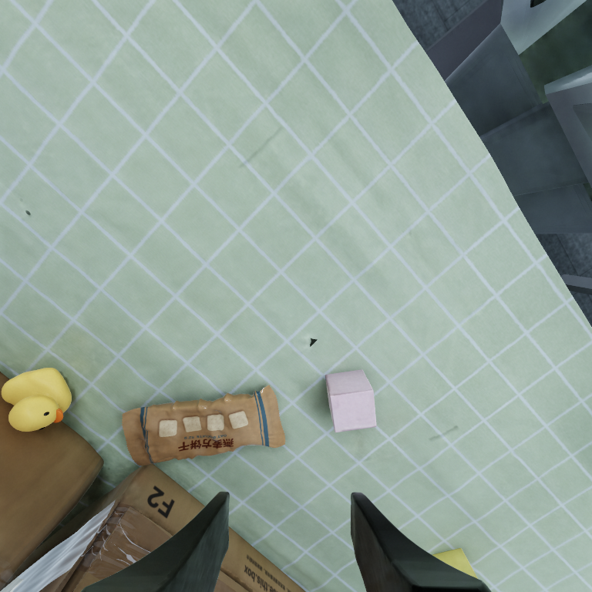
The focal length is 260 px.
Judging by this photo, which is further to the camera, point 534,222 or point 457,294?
point 534,222

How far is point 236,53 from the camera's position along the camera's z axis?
18.3 cm

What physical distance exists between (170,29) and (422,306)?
0.279 metres

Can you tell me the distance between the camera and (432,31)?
2.651 ft

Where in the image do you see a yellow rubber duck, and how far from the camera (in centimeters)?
(42,393), 21.8 centimeters

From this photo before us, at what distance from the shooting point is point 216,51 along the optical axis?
0.183 metres

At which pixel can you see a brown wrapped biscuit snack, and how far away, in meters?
(207, 436), 0.235 meters

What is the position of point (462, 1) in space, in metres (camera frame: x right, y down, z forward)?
(0.507, -0.893, 0.792)

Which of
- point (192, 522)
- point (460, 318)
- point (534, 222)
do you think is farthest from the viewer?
point (534, 222)

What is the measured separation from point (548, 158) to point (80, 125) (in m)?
0.520

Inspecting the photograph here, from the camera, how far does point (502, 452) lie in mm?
260

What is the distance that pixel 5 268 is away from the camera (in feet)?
0.707

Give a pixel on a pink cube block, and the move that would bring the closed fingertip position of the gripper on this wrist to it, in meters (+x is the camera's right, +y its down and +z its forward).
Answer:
[348,403], offset (0.044, -0.022, 0.079)

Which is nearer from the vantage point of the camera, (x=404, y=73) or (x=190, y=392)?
(x=404, y=73)

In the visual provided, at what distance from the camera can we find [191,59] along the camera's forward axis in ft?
0.603

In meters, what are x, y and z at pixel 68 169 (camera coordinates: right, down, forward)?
(-0.173, -0.097, 0.198)

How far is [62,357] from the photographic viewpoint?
0.766ft

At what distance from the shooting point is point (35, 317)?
0.225 meters

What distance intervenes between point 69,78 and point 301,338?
25.8 centimetres

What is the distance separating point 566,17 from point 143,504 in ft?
2.043
